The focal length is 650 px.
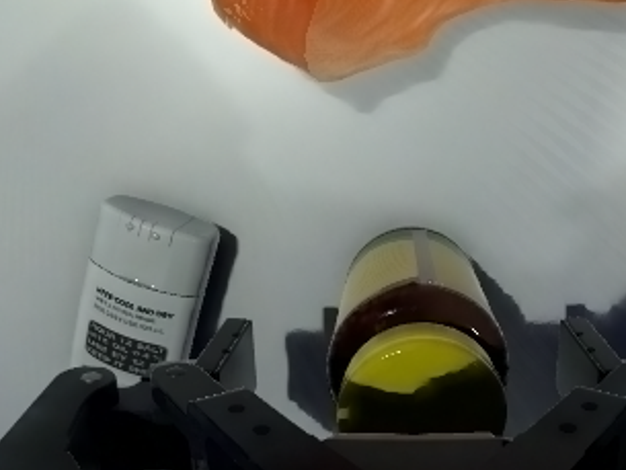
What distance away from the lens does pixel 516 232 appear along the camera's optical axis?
0.790 feet

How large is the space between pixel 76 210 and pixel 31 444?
17.1cm

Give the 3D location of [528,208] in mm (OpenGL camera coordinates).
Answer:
(82, 9, -238)

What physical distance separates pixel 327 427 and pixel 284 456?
0.18m

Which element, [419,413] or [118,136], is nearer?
[419,413]

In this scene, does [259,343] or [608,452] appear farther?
[259,343]

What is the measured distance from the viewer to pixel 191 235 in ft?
0.75

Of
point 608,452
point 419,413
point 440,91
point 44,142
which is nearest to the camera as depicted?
point 608,452

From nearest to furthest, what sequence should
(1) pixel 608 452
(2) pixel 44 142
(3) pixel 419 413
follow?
1. (1) pixel 608 452
2. (3) pixel 419 413
3. (2) pixel 44 142

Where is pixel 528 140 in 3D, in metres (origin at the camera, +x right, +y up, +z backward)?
(0.081, 0.035, -0.232)

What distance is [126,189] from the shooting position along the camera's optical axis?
10.08 inches

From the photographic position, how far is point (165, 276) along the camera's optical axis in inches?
9.05

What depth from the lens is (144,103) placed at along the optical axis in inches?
9.74

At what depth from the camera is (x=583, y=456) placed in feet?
0.29

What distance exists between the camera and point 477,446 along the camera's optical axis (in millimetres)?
107

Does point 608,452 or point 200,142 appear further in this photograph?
point 200,142

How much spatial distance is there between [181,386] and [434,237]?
0.12 meters

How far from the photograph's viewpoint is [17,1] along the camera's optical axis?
9.65 inches

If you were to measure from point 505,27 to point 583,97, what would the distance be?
40 mm

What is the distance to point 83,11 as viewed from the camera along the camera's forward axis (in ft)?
0.80

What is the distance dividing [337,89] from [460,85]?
0.05m

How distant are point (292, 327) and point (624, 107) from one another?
0.16 metres

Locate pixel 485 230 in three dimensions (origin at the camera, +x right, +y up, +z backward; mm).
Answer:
(66, 1, -242)
